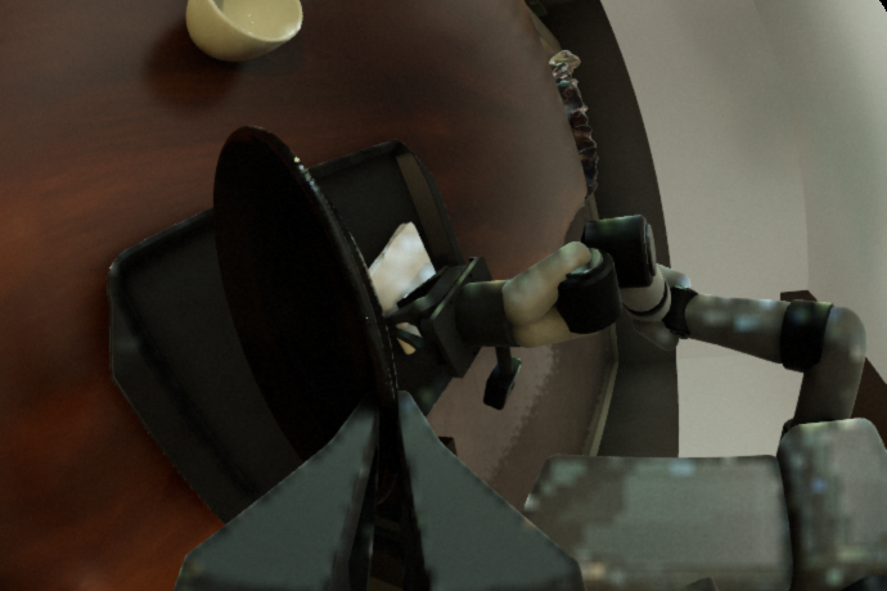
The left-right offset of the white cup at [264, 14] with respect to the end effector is 12 cm left.
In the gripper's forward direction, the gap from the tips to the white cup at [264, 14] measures 30 cm.
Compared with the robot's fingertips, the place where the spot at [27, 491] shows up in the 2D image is lower.
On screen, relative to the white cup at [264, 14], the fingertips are lower.
